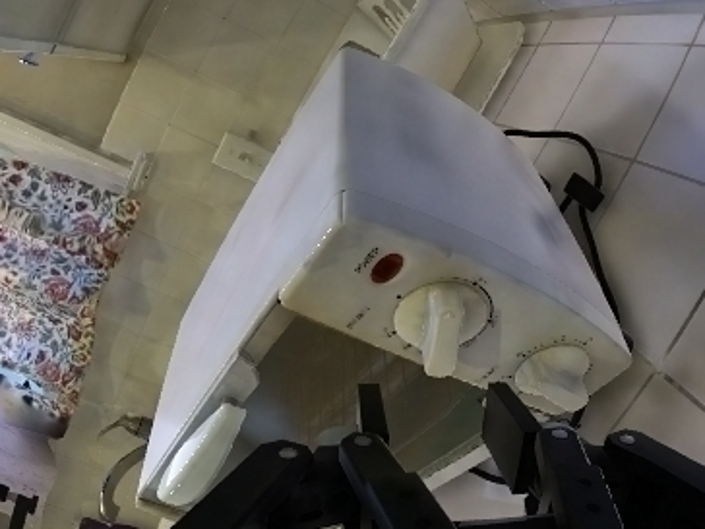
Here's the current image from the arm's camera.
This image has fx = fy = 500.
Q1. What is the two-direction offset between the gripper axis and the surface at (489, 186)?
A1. Right by 47mm / up by 74mm

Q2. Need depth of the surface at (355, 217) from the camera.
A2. 175mm

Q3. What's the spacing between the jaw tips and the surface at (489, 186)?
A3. 134mm

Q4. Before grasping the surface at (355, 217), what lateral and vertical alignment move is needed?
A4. Left by 26mm / up by 63mm

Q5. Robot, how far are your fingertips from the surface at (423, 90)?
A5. 239mm

